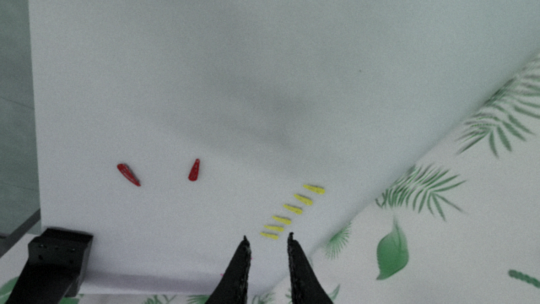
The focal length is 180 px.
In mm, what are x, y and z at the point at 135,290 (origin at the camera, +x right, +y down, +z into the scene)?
(-340, 351, 458)

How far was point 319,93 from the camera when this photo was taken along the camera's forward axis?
230mm

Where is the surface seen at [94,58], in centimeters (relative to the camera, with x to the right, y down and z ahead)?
(-17.6, -9.4, 18.2)

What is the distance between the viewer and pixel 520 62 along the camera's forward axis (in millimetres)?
240

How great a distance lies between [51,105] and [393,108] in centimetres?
41.9

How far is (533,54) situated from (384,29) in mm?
221

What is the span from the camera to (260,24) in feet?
0.599

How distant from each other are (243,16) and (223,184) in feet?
0.741

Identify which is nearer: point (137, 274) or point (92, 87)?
point (92, 87)

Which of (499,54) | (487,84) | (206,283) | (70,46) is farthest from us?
(206,283)

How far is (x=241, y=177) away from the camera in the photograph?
11.51 inches

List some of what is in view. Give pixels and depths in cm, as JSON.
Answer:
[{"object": "red hair clip", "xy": [120, 169], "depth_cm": 25.2}]

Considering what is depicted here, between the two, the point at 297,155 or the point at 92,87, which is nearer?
the point at 92,87

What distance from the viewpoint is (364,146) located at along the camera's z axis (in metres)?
0.288

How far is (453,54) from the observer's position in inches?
8.80

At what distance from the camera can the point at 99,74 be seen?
0.190 meters

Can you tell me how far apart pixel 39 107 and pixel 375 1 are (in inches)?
14.85

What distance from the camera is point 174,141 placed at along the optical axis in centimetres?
24.3
